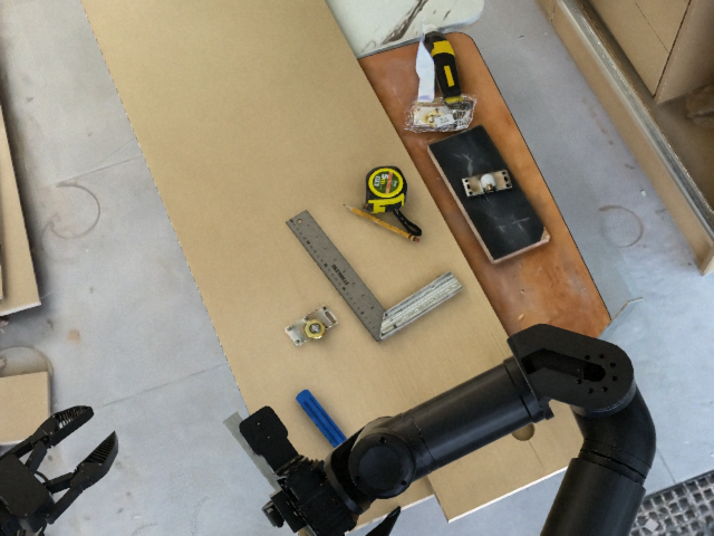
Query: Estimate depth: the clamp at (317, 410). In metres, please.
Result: 1.53 m.
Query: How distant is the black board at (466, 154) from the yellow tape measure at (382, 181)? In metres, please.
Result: 0.17 m.
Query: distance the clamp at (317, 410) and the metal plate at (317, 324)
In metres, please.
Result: 0.14 m.
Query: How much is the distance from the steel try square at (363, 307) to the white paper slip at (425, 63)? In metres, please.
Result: 0.48 m.
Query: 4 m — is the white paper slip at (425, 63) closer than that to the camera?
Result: Yes.
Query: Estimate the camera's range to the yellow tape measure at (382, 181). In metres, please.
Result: 1.69 m.
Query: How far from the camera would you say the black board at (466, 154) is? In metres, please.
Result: 1.76 m.
